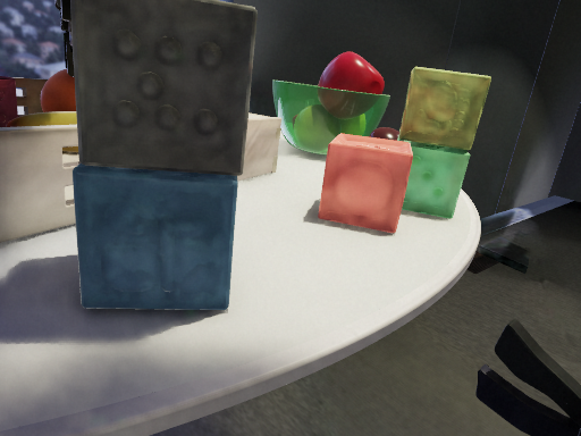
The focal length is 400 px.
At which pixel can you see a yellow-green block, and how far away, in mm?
(457, 116), 298 mm

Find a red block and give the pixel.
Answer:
[355,183]

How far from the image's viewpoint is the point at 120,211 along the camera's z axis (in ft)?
0.459

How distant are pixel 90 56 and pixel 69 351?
3.61 inches

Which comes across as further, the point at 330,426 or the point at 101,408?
the point at 330,426

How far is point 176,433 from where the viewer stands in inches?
52.50

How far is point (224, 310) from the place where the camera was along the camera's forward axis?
0.159 m

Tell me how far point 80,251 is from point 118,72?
2.45 inches

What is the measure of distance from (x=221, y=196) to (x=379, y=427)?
1.561 metres

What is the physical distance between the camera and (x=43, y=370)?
0.118 m

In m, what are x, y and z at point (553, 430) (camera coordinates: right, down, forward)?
(0.185, 0.150, 0.284)

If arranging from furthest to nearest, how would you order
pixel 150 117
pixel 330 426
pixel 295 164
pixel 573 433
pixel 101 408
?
pixel 330 426, pixel 295 164, pixel 573 433, pixel 150 117, pixel 101 408

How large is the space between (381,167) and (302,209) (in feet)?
0.218

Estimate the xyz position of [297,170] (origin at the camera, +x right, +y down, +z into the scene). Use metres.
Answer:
(0.008, -0.048, 0.413)

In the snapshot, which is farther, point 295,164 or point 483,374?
point 295,164

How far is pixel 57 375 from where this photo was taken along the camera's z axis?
11.7cm

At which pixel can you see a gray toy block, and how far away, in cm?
[165, 68], 12.8 cm

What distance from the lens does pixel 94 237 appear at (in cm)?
14.1

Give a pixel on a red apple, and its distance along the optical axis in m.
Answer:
(353, 66), 0.448 m

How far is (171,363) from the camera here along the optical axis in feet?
0.418

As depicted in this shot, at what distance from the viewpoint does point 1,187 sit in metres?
0.179
